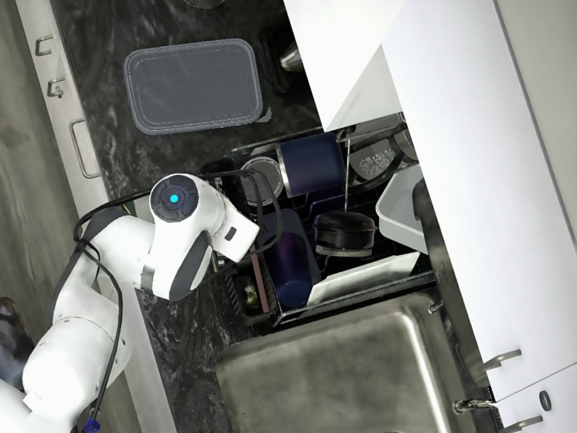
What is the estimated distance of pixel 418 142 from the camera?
266.3 cm

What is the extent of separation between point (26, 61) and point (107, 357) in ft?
5.925

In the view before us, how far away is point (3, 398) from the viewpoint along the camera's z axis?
2.772 meters

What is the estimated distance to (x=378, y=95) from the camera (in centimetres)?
303.1

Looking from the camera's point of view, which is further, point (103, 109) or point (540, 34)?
point (103, 109)

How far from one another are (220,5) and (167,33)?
0.105 metres

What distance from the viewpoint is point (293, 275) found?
3.419m

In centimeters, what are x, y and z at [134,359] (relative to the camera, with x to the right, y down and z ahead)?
(-29.1, 27.1, 403.5)

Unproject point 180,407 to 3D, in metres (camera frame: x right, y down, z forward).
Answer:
(-0.180, 0.317, 3.535)

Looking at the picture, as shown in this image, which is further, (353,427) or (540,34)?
(353,427)

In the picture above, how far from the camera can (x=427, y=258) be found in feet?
11.900

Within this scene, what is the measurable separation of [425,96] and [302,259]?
0.916m

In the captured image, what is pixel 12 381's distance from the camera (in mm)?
3545

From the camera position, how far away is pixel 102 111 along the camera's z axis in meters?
3.616

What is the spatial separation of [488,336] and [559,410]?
0.230 m

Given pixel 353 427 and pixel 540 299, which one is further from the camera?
pixel 353 427

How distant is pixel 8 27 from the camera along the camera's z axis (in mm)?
4525
